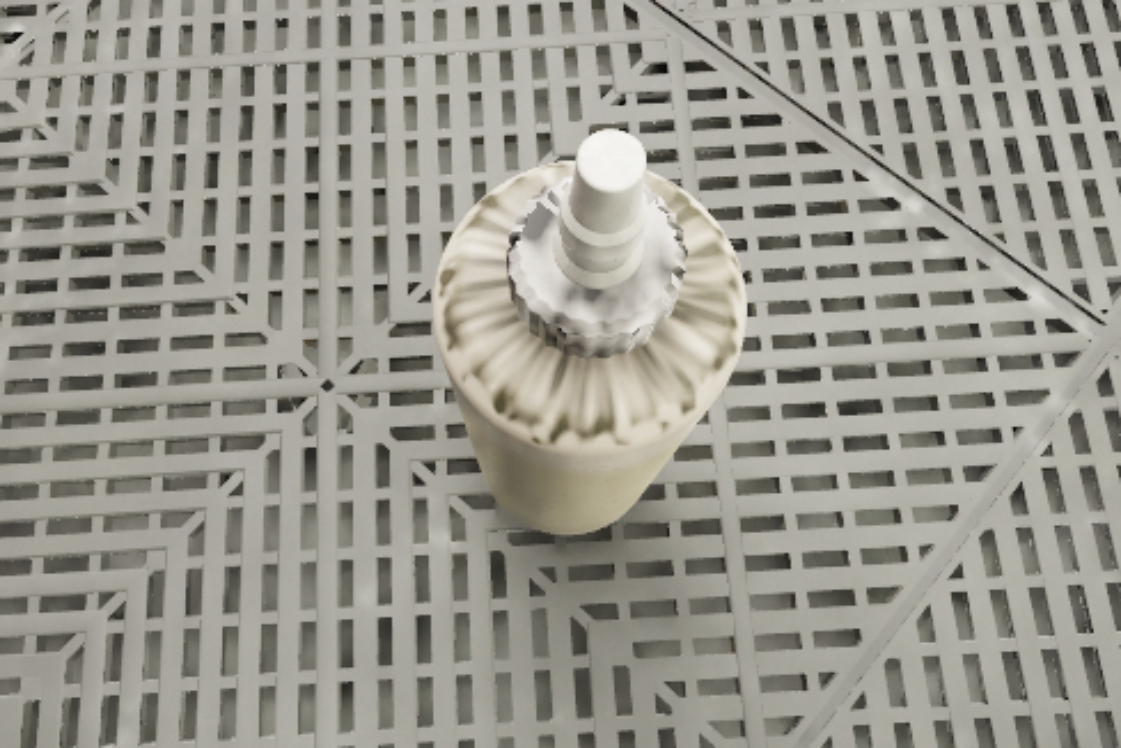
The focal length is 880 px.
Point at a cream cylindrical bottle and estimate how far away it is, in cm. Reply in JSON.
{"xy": [549, 446], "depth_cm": 16.3}
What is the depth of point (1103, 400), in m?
0.314
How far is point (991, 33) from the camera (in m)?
0.363
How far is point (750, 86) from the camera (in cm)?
35.3
